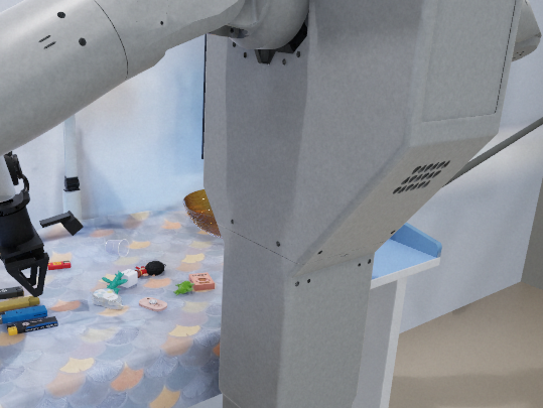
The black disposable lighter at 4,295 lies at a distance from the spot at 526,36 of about 1103 mm.
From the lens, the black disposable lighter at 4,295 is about 1167 mm away.
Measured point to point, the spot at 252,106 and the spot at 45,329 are 539 mm apart.
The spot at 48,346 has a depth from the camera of 1025 mm.
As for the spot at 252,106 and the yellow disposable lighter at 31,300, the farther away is the yellow disposable lighter at 31,300.
